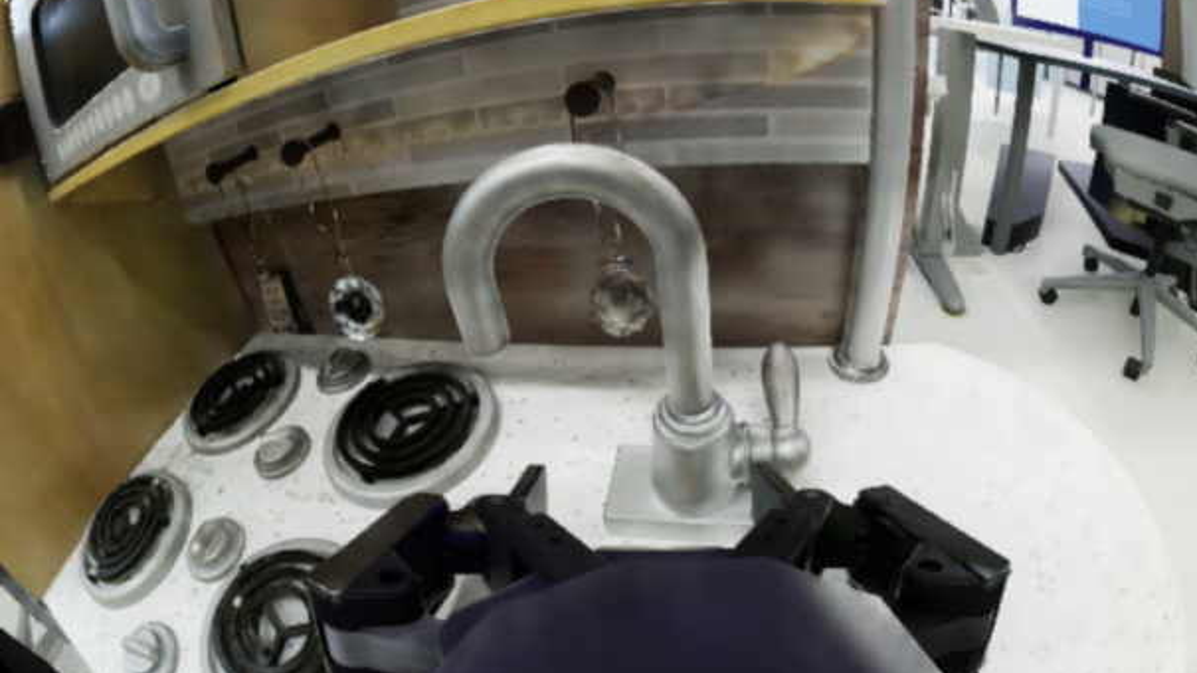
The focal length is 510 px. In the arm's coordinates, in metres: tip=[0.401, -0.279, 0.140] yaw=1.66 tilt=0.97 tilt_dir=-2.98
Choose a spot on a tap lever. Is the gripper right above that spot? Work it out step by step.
Tap lever: pixel (780, 394)
Spot straight below the gripper: (661, 572)
Offset right in the image ~ 0.066 m
Offset up in the image ~ 0.065 m
Image right, in the arm's axes = (cos(yaw), sin(yaw)) = (cos(1.66), sin(1.66)) = (-0.089, 0.996)
Image up, in the arm's axes = (-sin(yaw), cos(yaw)) = (-0.996, -0.089)
Move = offset right * image right + offset up * image up = 0.066 * (-0.089, 0.996) + 0.065 * (-0.996, -0.089) = (-0.071, 0.060) m
Goal = tip + move = (0.401, -0.279) + (-0.071, 0.060) = (0.330, -0.219) m
Distance to move = sqrt((-0.071)**2 + 0.060**2) = 0.093 m
Lined up (within 0.02 m)? 0.093 >= 0.02, so no
